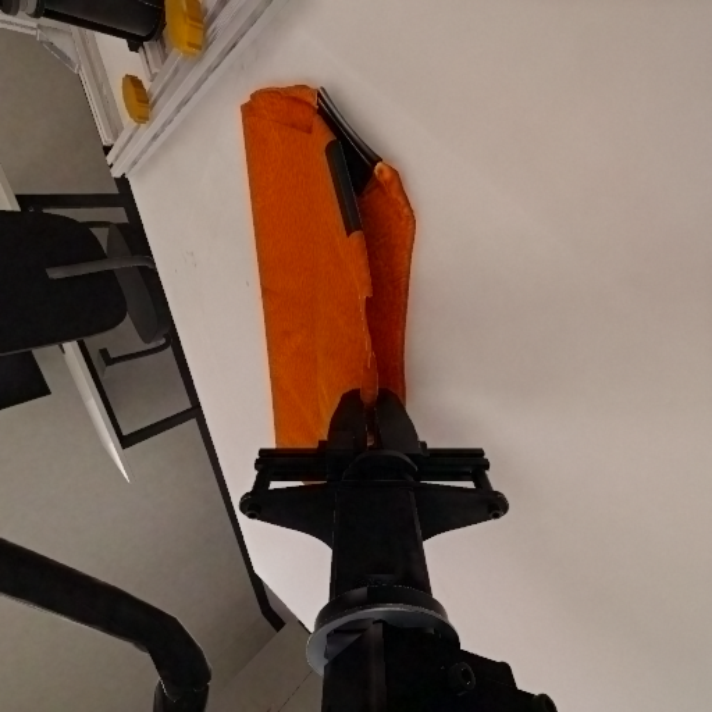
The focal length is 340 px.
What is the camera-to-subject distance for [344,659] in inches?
3.30

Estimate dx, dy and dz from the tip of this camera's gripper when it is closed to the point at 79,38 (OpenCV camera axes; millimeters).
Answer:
(-279, -341, 146)

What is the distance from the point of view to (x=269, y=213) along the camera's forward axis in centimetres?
23.3

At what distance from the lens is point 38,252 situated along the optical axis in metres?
1.118

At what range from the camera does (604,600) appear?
0.528 feet

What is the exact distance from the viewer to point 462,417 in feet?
0.600

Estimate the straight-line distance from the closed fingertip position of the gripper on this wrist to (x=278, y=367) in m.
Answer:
0.134

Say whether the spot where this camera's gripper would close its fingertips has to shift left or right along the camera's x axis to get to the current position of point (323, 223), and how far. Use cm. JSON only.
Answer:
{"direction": "left", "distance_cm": 2.6}

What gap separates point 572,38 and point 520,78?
0.016 meters

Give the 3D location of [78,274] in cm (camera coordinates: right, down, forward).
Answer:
(-96.2, -28.2, 116.9)

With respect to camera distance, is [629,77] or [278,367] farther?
[278,367]

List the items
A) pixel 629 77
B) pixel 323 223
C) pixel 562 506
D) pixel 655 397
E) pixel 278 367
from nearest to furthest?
pixel 629 77 → pixel 655 397 → pixel 562 506 → pixel 323 223 → pixel 278 367

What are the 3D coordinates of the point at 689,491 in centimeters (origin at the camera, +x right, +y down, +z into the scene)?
(12.3, 5.0, 12.4)

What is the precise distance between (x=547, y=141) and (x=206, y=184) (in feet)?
0.869

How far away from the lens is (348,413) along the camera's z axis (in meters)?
0.160

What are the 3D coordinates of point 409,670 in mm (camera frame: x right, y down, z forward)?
(12, 70, 75)

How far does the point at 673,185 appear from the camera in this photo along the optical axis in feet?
0.334

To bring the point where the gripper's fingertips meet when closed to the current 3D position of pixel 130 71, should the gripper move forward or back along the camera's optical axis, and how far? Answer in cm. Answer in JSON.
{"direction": "forward", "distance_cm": 12.8}

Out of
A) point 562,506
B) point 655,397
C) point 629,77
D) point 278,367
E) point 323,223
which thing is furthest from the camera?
point 278,367

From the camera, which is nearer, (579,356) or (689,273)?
(689,273)

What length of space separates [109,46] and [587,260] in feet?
1.522

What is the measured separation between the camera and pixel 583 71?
4.22 inches

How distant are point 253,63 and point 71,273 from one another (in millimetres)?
1307

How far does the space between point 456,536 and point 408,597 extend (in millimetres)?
151

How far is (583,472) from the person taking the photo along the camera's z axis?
148mm

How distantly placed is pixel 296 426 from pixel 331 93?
0.240 m
